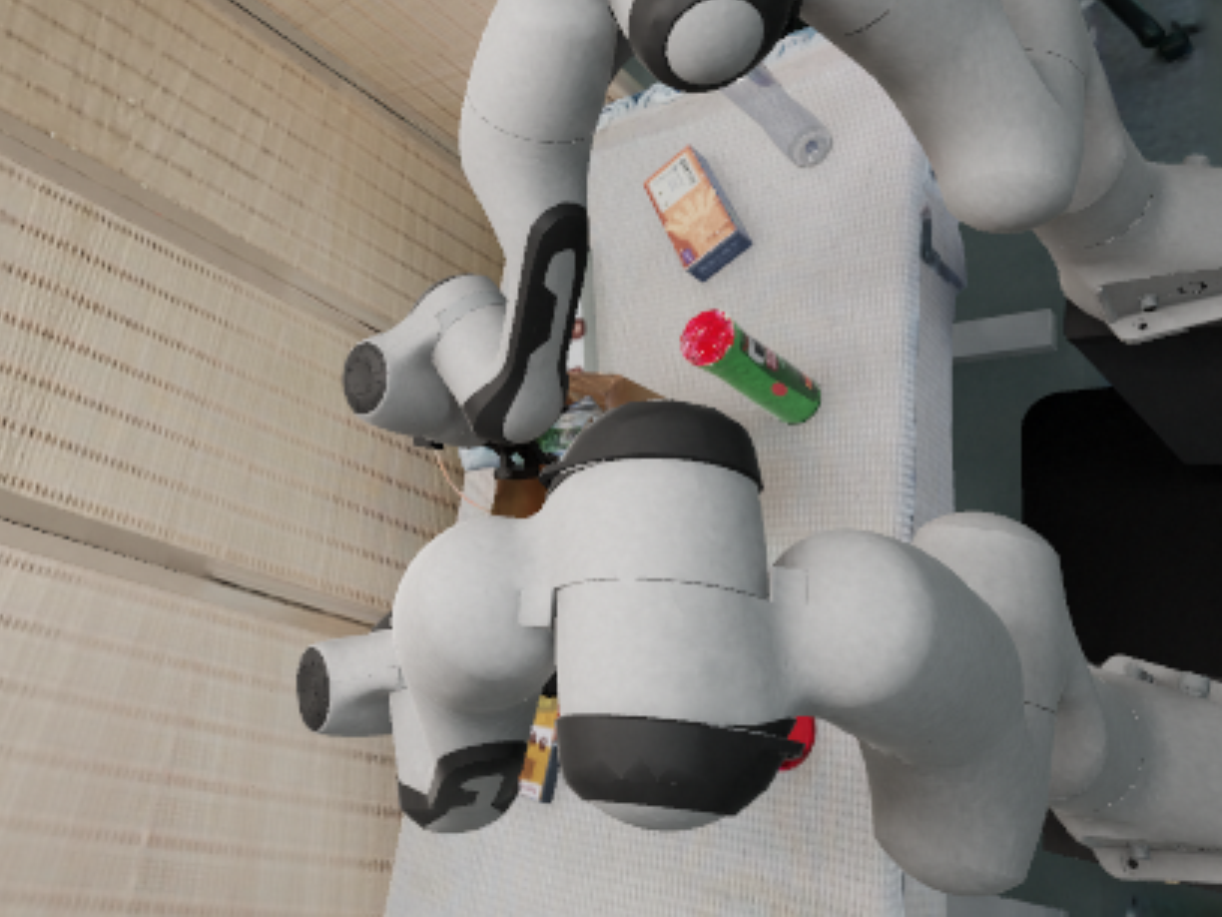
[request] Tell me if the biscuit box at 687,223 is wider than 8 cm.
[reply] Yes
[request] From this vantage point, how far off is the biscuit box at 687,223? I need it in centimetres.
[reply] 154
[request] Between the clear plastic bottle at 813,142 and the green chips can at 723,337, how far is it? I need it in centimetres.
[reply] 40
